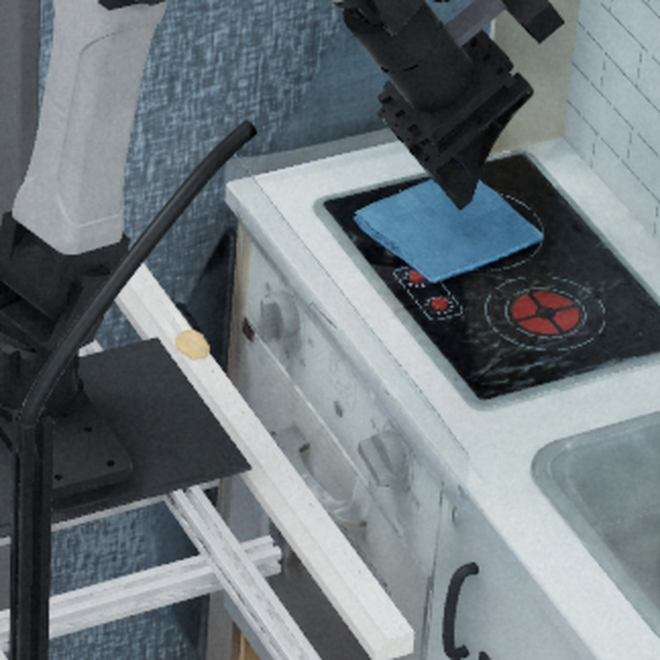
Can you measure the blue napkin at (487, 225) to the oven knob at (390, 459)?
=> 0.8 ft
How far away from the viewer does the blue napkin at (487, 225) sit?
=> 9.9 ft
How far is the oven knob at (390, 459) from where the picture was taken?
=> 9.4 ft
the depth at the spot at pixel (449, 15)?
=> 10.4 ft
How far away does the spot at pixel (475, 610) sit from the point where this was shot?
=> 9.3 ft
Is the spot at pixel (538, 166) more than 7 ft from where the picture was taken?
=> yes
